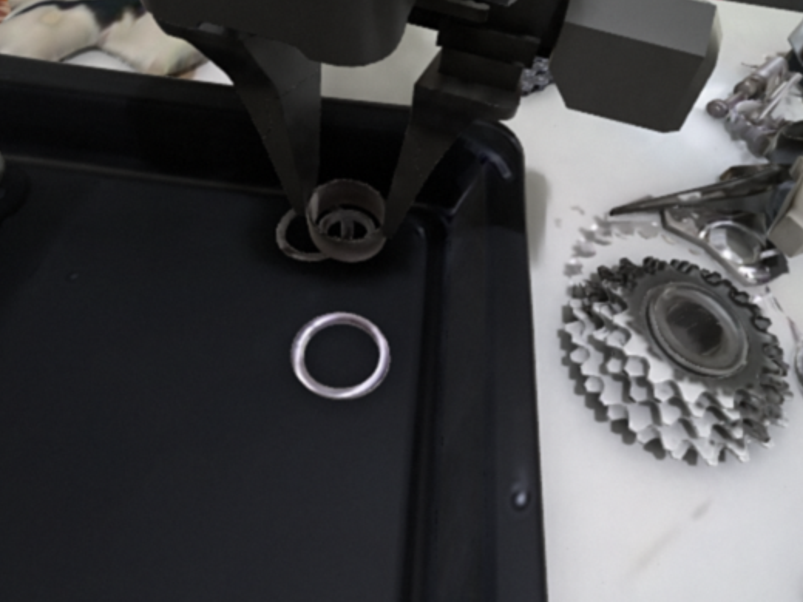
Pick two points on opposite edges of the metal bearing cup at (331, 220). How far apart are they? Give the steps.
True size ~ 3.2 cm
Edges: (331, 180), (331, 257)
Apparent size = 257 - 180 = 77 px
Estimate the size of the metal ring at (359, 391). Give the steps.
True size ~ 3.7 cm
Edges: (290, 356), (389, 356)
Apparent size = 389 - 290 = 99 px
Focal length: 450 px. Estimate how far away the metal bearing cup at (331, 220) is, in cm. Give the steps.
Distance from the camera = focal length * true size / apparent size = 450 * 3.2 / 77 = 18.7 cm
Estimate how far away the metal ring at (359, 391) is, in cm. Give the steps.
Distance from the camera = focal length * true size / apparent size = 450 * 3.7 / 99 = 16.8 cm
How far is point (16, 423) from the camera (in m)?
0.155
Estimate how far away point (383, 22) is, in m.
0.074
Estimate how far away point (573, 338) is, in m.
0.186
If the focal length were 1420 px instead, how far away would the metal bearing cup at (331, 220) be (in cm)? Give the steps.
Distance from the camera = focal length * true size / apparent size = 1420 * 3.2 / 77 = 59.0 cm
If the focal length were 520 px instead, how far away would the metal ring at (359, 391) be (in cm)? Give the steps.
Distance from the camera = focal length * true size / apparent size = 520 * 3.7 / 99 = 19.4 cm
